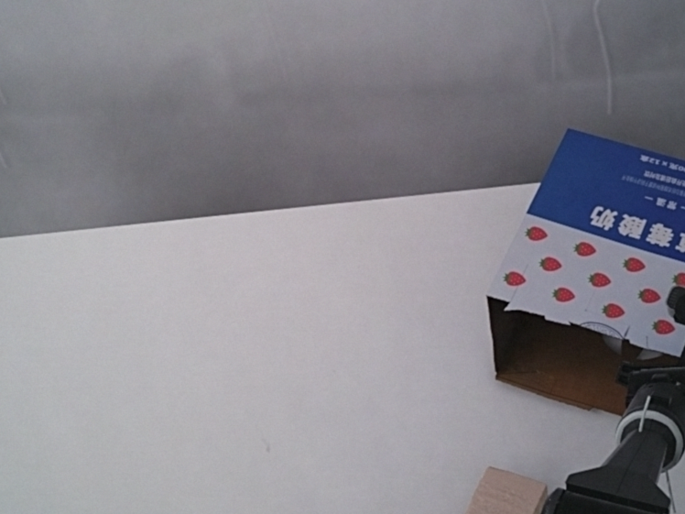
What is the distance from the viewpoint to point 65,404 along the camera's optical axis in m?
2.520

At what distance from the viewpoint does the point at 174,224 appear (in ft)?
8.636

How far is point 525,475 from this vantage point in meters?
2.420

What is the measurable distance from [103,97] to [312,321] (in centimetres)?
47.2

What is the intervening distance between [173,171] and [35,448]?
0.578 meters

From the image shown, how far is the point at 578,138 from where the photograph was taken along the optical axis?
2.477 metres

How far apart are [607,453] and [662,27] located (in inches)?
21.55

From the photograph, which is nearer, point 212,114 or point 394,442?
point 394,442

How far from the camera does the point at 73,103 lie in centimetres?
289.1

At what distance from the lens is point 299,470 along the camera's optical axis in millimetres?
2449

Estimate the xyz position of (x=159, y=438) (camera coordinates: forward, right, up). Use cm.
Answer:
(248.6, -17.6, -17.4)

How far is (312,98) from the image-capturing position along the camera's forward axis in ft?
9.470

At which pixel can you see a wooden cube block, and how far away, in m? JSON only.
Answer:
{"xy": [510, 496], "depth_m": 2.340}

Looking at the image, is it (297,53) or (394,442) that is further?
(297,53)

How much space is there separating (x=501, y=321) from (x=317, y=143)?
1.893 feet

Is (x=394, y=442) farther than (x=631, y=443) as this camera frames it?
Yes

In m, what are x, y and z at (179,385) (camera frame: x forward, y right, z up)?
(2.519, -0.159, -0.125)

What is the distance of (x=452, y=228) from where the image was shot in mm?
2593
